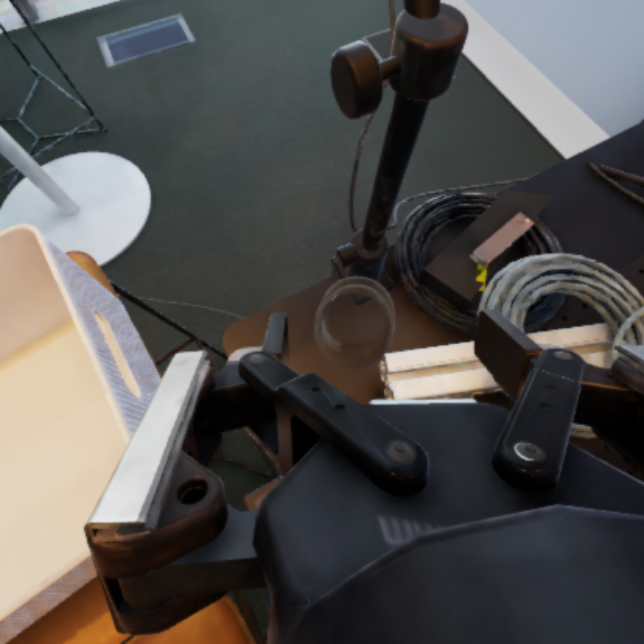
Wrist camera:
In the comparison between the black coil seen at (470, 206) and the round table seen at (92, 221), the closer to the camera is the black coil.
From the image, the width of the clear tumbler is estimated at 7 cm.
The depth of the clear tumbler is 29 cm.
